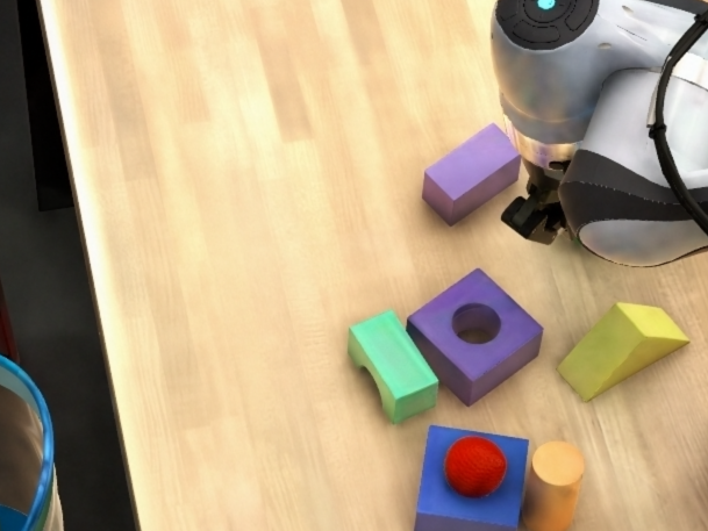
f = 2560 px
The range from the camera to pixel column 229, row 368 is 1.97 meters.
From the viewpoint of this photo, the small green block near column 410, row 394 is 1.92 meters away.
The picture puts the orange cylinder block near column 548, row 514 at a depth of 1.87 meters.
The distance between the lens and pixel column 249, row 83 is 2.13 meters.
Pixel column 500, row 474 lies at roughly 1.86 meters from the camera.
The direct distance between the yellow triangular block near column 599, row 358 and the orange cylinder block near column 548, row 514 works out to 0.15 meters.
